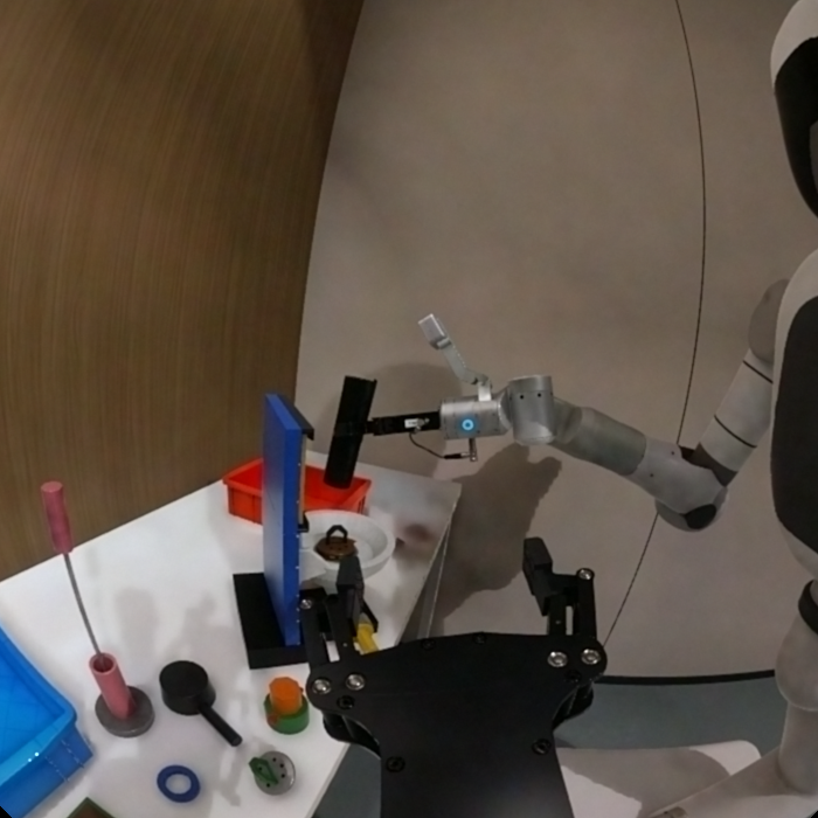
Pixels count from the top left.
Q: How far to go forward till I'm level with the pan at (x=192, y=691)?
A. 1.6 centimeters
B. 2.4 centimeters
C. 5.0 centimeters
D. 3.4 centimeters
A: C.
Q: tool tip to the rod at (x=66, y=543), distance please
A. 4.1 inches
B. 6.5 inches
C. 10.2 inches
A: C.
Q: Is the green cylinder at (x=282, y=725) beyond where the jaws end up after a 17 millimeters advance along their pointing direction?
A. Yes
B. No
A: A.
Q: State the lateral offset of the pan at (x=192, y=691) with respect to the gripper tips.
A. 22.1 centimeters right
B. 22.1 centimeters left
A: B.
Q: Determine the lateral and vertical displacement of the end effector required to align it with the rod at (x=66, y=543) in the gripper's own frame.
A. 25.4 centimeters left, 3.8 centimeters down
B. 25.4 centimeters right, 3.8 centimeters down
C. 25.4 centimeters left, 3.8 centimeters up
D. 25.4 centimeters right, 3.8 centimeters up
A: A.
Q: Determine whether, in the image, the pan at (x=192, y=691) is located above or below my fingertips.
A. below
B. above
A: A.
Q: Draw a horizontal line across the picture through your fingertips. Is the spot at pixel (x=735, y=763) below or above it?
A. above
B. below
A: B.
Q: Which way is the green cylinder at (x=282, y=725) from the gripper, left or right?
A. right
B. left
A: B.
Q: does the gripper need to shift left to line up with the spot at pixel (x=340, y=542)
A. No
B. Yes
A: B.
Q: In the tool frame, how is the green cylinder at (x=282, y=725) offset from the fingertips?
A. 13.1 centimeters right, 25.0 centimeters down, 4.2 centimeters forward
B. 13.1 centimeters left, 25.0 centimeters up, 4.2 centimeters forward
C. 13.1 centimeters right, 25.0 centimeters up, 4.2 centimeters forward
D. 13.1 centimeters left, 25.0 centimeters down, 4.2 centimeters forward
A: D.
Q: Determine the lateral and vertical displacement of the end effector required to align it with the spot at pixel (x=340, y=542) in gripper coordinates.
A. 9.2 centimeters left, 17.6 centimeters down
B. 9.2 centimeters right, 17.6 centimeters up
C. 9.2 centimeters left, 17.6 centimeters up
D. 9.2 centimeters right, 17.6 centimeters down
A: A.
